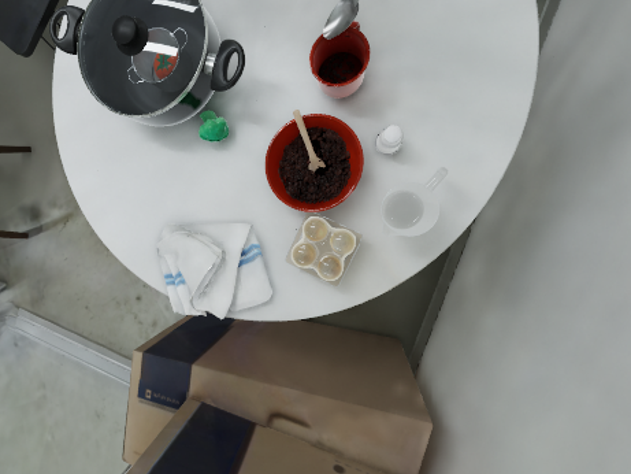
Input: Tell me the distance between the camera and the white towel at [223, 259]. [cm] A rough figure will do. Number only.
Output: 67
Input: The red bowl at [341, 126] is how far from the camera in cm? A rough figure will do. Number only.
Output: 61
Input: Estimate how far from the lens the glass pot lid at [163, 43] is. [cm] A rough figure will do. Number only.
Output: 54
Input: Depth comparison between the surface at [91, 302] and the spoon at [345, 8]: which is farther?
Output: surface at [91, 302]
